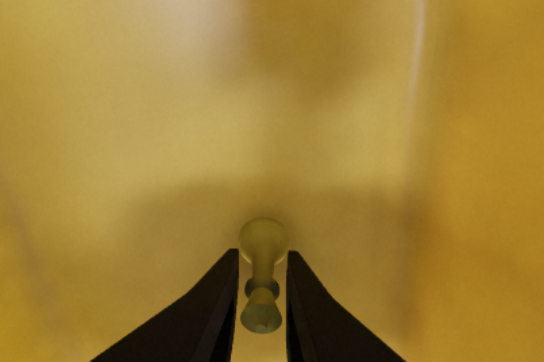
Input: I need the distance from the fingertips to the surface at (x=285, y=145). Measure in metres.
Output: 0.039
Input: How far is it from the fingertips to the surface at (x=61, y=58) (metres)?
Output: 0.084
